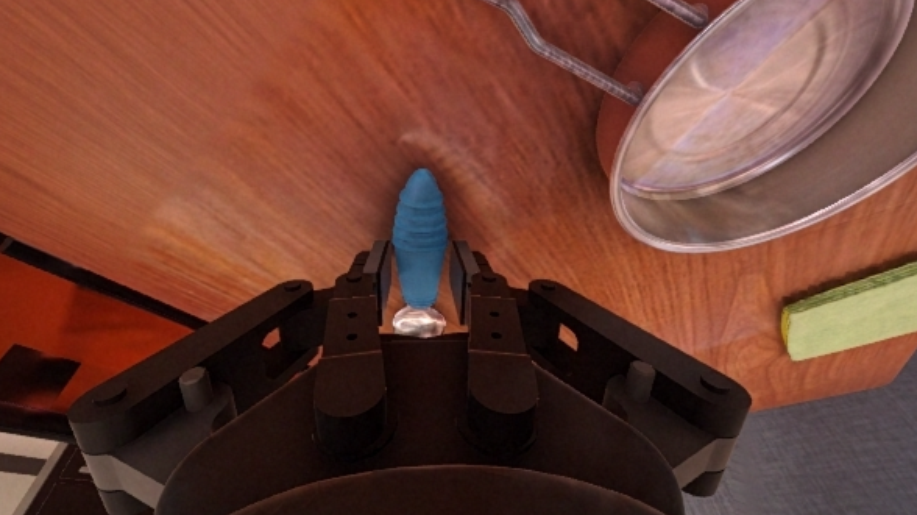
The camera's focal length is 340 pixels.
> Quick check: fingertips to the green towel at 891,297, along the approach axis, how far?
about 2.3 cm
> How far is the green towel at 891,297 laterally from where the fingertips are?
27.3 cm to the right
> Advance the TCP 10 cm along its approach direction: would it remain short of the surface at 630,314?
no
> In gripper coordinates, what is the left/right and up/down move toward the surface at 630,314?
13.5 cm to the right and 5.7 cm down
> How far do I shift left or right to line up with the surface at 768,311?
22.7 cm to the right
